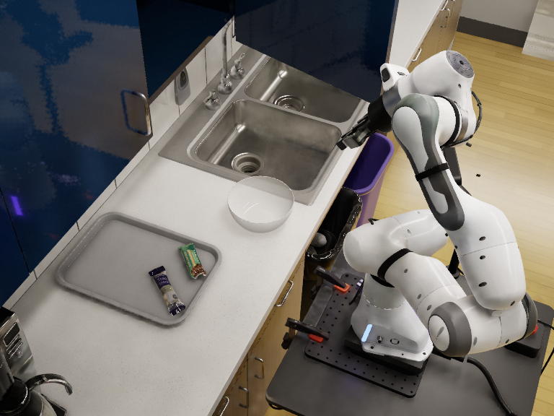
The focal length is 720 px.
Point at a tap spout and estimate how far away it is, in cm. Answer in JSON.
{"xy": [224, 32], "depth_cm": 247.9}
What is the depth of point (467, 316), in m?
1.34
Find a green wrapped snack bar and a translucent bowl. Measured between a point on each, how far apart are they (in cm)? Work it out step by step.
Green wrapped snack bar: pixel (194, 262), depth ≈ 205.0 cm
Translucent bowl: pixel (263, 209), depth ≈ 224.5 cm
Gap in the image plane ≈ 24.5 cm
Depth gap = 224.5 - 205.0 = 19.5 cm
Straight-line distance = sqrt(gap in the image plane^2 + depth gap^2) = sqrt(24.5^2 + 19.5^2) = 31.3 cm
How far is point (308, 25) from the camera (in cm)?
168.3
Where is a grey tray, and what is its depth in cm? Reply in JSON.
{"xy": [97, 274], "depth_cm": 204.4}
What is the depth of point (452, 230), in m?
1.32
